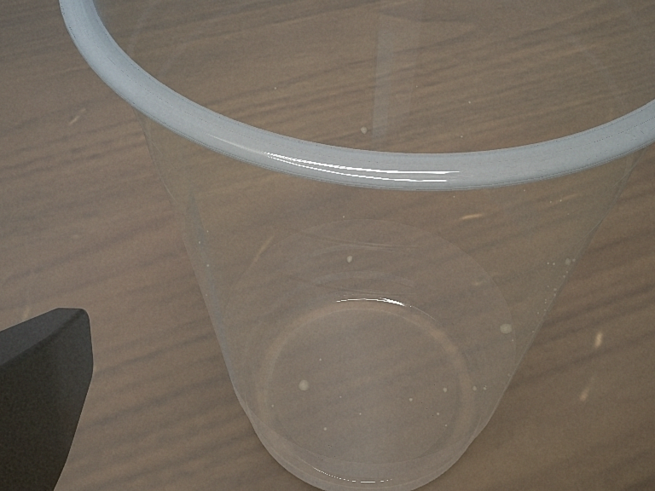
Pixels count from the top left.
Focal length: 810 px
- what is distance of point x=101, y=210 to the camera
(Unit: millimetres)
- In camera coordinates, point x=101, y=210 has a depth of 248 mm.
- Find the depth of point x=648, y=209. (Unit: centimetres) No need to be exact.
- From the viewpoint of this photo, point x=648, y=209 is 25 cm away.
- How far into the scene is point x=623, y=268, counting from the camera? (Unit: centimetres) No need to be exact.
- Point x=623, y=268 lies at roughly 23 cm from the camera.
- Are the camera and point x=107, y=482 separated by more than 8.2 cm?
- Yes
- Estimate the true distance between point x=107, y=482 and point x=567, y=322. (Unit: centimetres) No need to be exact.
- The distance from point x=107, y=482 to point x=567, y=322 is 13 cm.
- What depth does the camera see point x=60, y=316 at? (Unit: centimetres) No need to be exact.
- Measured from the camera, point x=60, y=316 is 11 cm away.
